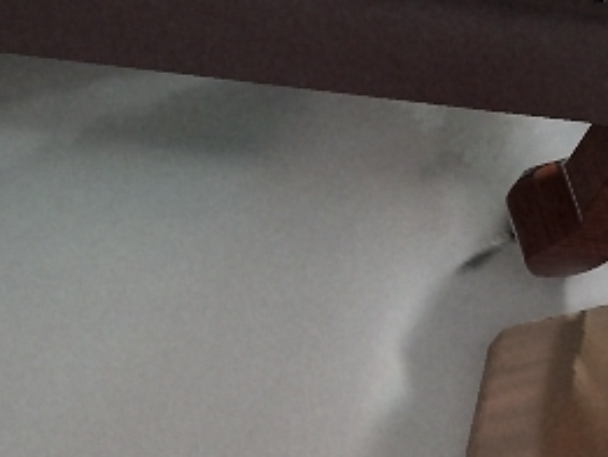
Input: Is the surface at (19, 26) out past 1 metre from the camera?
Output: Yes.
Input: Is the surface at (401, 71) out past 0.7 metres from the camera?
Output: Yes.
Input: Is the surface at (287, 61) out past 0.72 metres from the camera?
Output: Yes.
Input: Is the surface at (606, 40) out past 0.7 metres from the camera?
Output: Yes.
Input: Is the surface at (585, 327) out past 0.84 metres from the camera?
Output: Yes.
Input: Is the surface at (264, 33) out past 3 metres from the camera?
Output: No.
